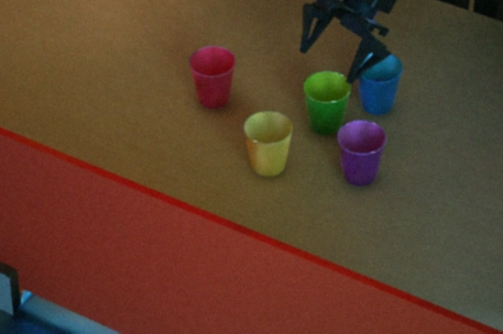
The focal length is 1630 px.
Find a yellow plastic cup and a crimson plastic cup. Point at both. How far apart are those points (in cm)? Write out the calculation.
Yellow plastic cup: pixel (273, 140), depth ≈ 259.7 cm
Crimson plastic cup: pixel (211, 64), depth ≈ 270.5 cm
Offset in the image plane ≈ 16.0 cm
Depth offset = 270.5 − 259.7 = 10.8 cm
Straight-line distance = √(offset in the image plane² + depth offset²) = √(16.0² + 10.8²) = 19.3 cm
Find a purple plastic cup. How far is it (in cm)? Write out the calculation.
Position in the image: (360, 164)
Edge pixels: (361, 120), (361, 186)
Apparent span = 186 − 120 = 66 px
Physical span ≈ 10.3 cm
Distance from the camera = focal length × physical span / apparent span = 1630 × 10.3 / 66 = 254.4 cm
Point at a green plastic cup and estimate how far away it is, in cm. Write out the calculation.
Position in the image: (330, 100)
Edge pixels: (326, 71), (326, 135)
Apparent span = 135 − 71 = 64 px
Physical span ≈ 10.3 cm
Distance from the camera = focal length × physical span / apparent span = 1630 × 10.3 / 64 = 262.3 cm
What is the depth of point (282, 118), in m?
2.565
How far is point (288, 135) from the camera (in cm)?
252.5
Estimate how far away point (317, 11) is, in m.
2.569
